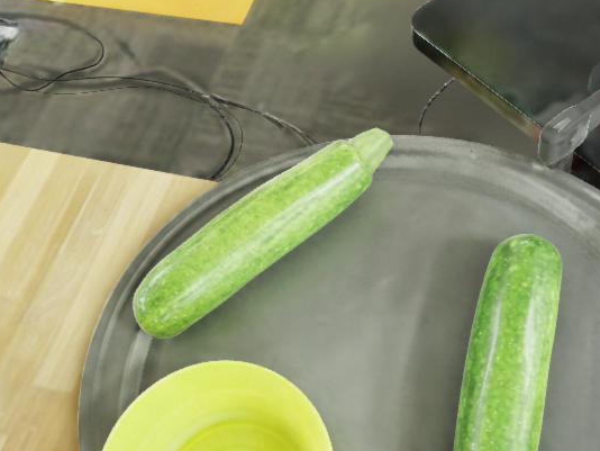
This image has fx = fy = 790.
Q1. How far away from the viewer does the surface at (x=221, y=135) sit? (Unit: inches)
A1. 60.9 inches

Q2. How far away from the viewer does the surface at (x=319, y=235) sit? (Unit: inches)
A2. 19.8 inches

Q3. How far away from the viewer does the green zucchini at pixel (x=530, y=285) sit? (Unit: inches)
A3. 16.4 inches

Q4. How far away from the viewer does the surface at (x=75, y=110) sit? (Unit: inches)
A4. 65.0 inches

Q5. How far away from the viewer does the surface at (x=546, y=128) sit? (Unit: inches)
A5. 18.1 inches

